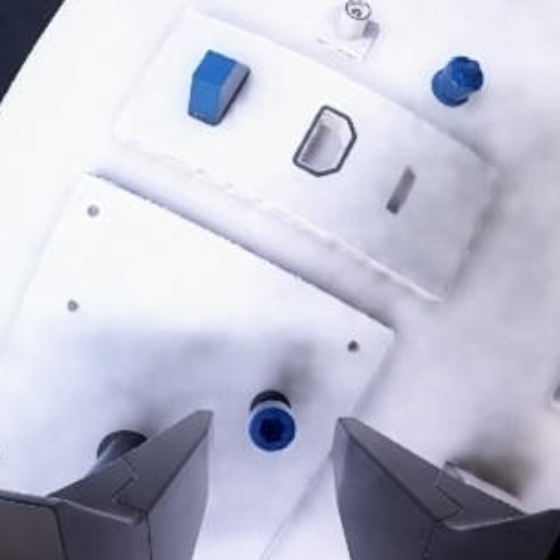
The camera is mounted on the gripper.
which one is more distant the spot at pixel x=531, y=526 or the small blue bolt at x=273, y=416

the small blue bolt at x=273, y=416

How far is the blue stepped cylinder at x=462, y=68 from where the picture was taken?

13.6 centimeters

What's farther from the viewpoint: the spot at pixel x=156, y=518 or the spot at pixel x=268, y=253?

the spot at pixel x=268, y=253

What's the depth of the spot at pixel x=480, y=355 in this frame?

15.0 centimeters

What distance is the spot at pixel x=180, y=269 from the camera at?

13.5 centimeters

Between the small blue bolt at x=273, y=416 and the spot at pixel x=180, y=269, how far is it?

5.1 centimeters

